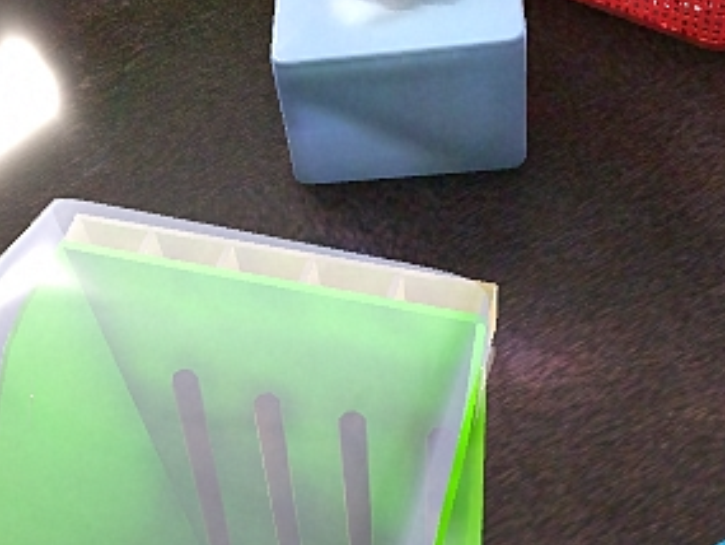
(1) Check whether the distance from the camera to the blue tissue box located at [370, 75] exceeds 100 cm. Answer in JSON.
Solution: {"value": false}
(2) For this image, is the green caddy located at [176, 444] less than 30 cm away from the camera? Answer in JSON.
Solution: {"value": true}
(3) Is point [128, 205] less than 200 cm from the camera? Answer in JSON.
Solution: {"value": true}
